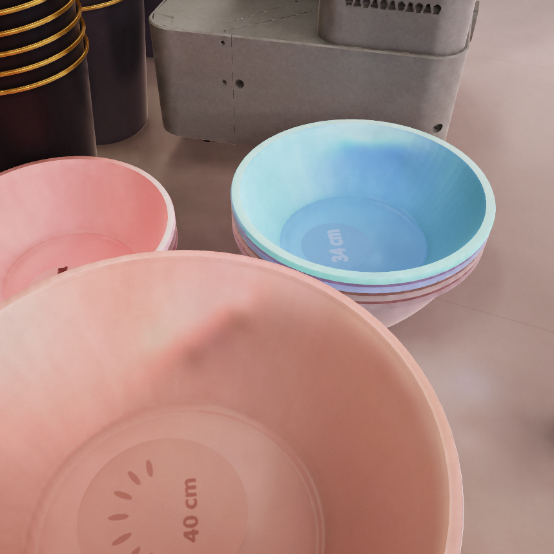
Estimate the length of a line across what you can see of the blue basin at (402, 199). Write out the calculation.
True size ≈ 33.7 cm
Edges: (231, 202), (495, 202)
Size in the image = 495 - 231 = 264 px
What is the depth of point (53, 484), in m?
0.538
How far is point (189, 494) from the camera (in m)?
0.530
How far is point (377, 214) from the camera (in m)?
0.924
